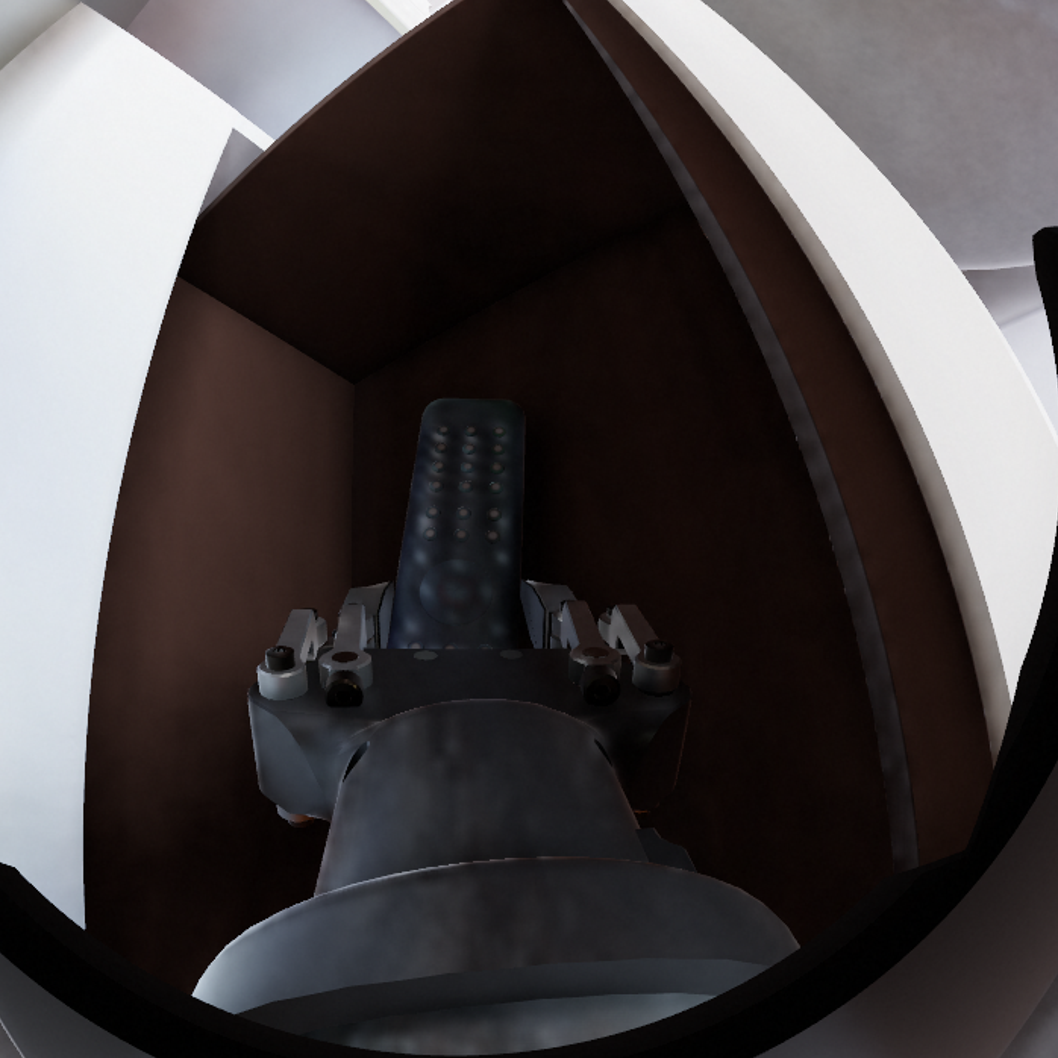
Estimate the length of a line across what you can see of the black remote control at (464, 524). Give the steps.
True size ≈ 4.6 cm
Edges: (404, 522), (522, 526)
Size in the image = √((522 - 404)² + (526 - 522)²) = 118 px
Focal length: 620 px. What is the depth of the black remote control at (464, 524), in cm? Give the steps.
Depth = focal length × true size / size in the image = 620 × 4.6 / 118 = 24.2 cm
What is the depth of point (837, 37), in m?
0.150
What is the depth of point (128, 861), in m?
0.186
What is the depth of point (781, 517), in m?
0.207
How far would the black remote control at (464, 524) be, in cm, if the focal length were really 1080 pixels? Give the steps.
Depth = focal length × true size / size in the image = 1080 × 4.6 / 118 = 42.1 cm
